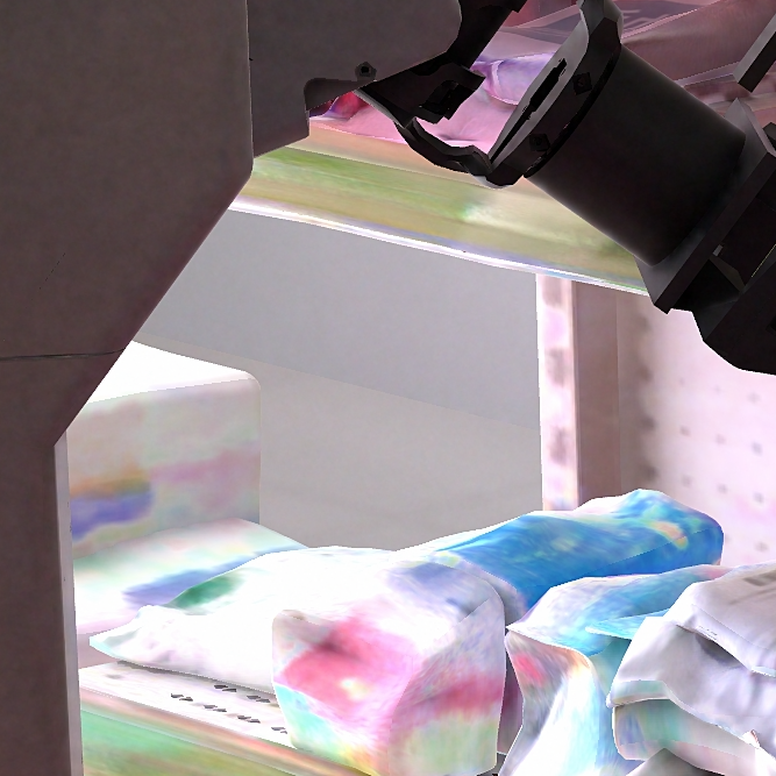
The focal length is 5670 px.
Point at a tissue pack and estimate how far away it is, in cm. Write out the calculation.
Position in the image: (391, 631)
Opposite edges: (271, 667), (506, 667)
Size in the image = 506 - 271 = 235 px
Real size: about 10.6 cm
Distance from the camera = focal length * real size / size in the image = 5670 * 10.6 / 235 = 255.8 cm
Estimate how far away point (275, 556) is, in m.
2.70
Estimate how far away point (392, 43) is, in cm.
189.5
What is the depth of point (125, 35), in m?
1.59
